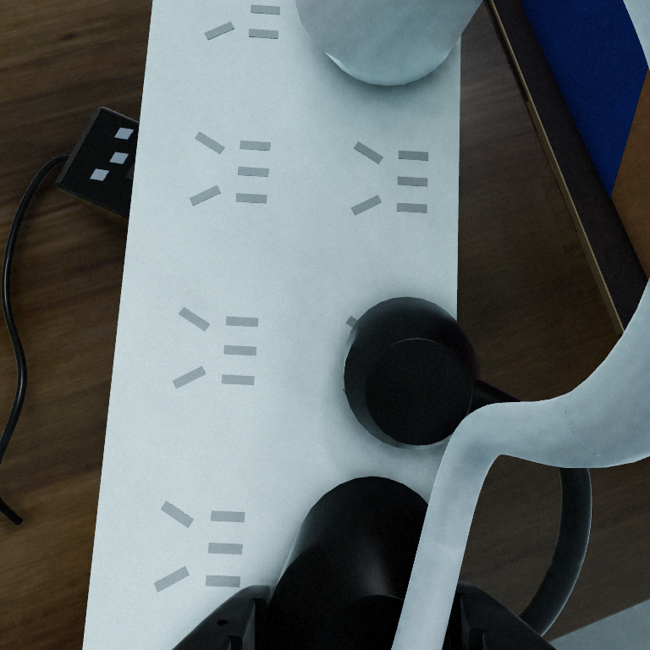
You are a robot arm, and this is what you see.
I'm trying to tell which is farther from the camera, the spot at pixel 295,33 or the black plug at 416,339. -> spot at pixel 295,33
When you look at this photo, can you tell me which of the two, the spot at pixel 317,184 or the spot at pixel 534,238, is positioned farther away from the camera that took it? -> spot at pixel 534,238
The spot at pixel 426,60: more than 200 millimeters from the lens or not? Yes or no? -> No
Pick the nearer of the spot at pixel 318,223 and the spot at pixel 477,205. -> spot at pixel 318,223
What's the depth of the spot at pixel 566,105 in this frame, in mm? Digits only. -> 205
